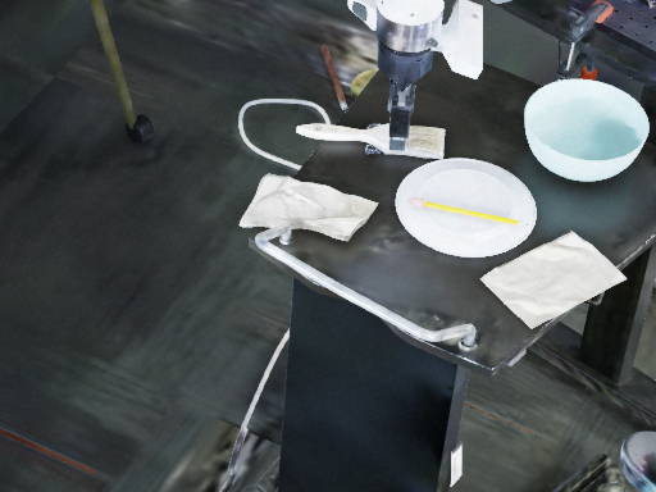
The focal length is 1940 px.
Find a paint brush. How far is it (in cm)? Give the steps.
Location: (429, 146)
Endpoints: (297, 132), (444, 143)
Apparent size = sqrt((444 - 297)^2 + (143 - 132)^2) = 147 px
Actual size: about 20.4 cm
Depth = focal length * actual size / apparent size = 1940 * 20.4 / 147 = 269.2 cm
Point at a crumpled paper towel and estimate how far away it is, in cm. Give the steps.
Location: (308, 206)
Endpoints: (253, 199), (370, 215)
Apparent size = sqrt((370 - 253)^2 + (215 - 199)^2) = 118 px
Actual size: about 16.0 cm
Depth = focal length * actual size / apparent size = 1940 * 16.0 / 118 = 263.1 cm
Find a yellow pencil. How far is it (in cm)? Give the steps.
Location: (423, 203)
Endpoints: (407, 200), (519, 225)
Apparent size = sqrt((519 - 407)^2 + (225 - 200)^2) = 115 px
Actual size: about 15.2 cm
Depth = focal length * actual size / apparent size = 1940 * 15.2 / 115 = 256.4 cm
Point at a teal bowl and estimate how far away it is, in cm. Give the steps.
Location: (616, 132)
Endpoints: (525, 130), (647, 130)
Apparent size = 647 - 525 = 122 px
Actual size: about 17.5 cm
Depth = focal length * actual size / apparent size = 1940 * 17.5 / 122 = 278.3 cm
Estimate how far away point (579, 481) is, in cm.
306.4
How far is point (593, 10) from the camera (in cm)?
275.2
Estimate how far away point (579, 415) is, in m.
3.288
